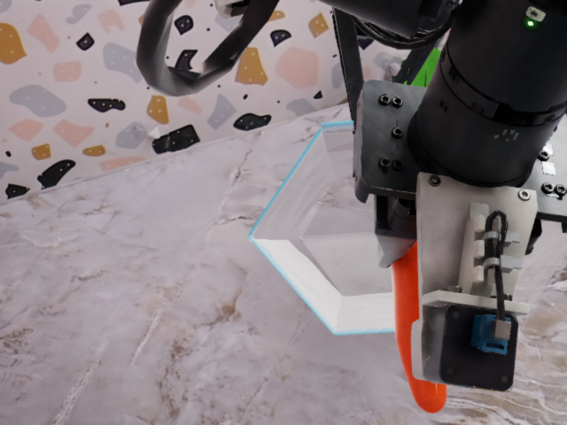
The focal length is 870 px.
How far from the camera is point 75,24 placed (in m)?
0.959

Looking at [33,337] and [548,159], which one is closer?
[548,159]

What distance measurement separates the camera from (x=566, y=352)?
72.0 cm

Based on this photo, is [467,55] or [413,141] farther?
[413,141]

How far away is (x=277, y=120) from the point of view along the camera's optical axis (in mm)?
1117

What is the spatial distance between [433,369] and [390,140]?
0.107m

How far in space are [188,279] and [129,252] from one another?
7.9cm

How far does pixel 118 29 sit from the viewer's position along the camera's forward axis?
3.212 ft

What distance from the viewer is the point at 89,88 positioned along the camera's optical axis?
1.003 meters

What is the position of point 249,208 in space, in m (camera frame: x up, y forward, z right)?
(0.004, 0.915, -0.036)

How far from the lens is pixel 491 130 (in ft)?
1.147

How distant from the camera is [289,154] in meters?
0.987

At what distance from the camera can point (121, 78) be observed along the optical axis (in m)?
1.010

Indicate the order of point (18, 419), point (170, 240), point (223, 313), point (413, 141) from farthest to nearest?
point (170, 240), point (223, 313), point (18, 419), point (413, 141)

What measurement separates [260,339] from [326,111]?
1.240 ft

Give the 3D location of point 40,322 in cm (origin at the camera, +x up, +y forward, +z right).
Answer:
(-10.2, 81.0, -22.6)

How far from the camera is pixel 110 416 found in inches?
28.10

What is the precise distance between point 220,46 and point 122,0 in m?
0.674

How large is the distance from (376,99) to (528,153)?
0.078 metres

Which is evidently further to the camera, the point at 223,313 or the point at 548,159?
the point at 223,313

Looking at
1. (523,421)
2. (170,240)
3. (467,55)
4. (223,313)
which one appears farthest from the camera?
(170,240)

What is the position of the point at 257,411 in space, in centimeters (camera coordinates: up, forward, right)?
(-16.0, 70.3, -2.1)

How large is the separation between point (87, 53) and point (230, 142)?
19.0 centimetres
